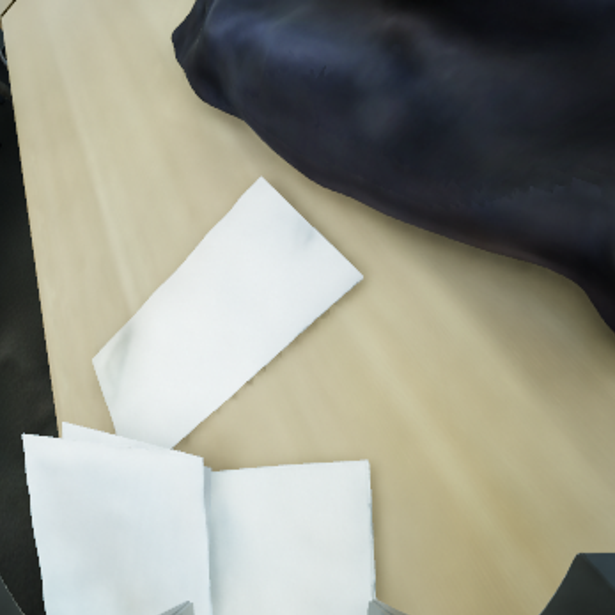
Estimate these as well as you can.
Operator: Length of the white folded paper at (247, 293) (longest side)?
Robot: 193 mm
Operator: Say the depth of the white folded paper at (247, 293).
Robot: 276 mm
